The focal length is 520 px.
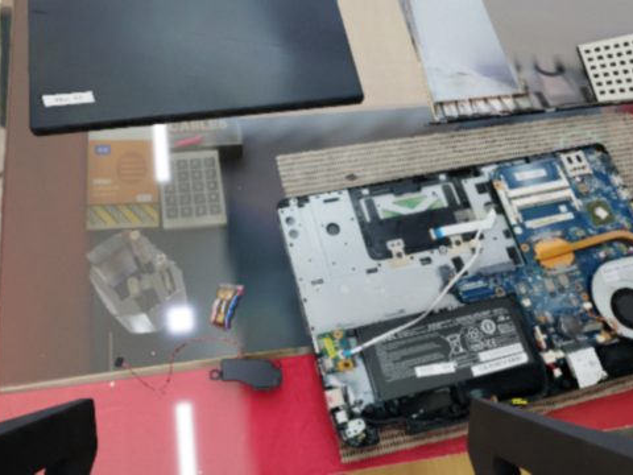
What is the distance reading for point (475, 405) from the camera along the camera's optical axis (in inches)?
4.86

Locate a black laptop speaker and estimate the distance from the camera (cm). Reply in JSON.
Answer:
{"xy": [255, 376], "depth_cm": 46.1}

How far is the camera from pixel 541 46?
0.668 meters

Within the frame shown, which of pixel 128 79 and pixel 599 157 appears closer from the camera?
pixel 128 79

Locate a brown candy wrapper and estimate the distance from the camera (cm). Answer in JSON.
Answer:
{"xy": [220, 306], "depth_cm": 47.6}

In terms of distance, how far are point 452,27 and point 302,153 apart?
10.60 inches

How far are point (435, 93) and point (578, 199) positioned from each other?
19.4 centimetres

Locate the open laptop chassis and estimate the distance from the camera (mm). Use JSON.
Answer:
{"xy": [368, 283], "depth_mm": 510}

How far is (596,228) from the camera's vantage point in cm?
56.8

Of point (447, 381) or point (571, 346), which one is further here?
point (571, 346)

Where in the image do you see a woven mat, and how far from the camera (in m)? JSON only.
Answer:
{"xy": [596, 135], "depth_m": 0.630}

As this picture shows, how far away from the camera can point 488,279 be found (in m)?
0.527

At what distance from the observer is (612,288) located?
539mm

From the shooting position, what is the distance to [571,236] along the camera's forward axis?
0.560 m

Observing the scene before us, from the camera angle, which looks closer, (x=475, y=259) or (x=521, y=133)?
(x=475, y=259)

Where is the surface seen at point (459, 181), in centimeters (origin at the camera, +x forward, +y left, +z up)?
(57.3, -15.3, 6.0)

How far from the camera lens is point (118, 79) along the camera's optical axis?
0.525 m

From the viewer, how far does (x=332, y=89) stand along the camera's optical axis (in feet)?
1.841

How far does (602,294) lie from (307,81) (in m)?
0.368

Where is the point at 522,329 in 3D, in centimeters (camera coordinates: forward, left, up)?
(50.4, -19.3, -8.6)

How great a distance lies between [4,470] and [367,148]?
522mm
